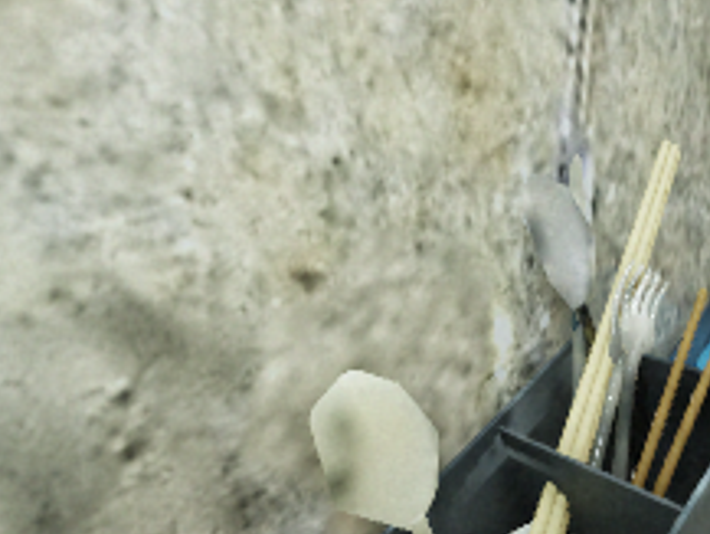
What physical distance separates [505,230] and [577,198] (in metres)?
0.041

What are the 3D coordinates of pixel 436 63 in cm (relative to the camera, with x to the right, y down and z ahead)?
(2.8, -6.7, 21.6)

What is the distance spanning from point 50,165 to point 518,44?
15.5 centimetres

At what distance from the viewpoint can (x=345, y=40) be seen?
19.6 centimetres

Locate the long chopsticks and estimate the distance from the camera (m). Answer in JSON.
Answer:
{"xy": [649, 217], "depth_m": 0.272}

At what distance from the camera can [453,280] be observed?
23.9cm

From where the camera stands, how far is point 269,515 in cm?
21.3

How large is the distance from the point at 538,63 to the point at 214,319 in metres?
0.149

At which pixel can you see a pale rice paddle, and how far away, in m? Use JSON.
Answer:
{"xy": [374, 473], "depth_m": 0.211}

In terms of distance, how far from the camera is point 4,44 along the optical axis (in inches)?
6.05

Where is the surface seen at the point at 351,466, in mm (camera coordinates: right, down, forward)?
(2, 58, 206)

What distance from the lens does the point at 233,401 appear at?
19.9 centimetres

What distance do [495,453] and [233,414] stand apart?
114 millimetres

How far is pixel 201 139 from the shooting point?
17.9cm

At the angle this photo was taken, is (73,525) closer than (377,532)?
Yes

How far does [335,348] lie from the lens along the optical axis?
21.5 cm

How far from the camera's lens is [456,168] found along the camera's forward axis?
9.05 inches
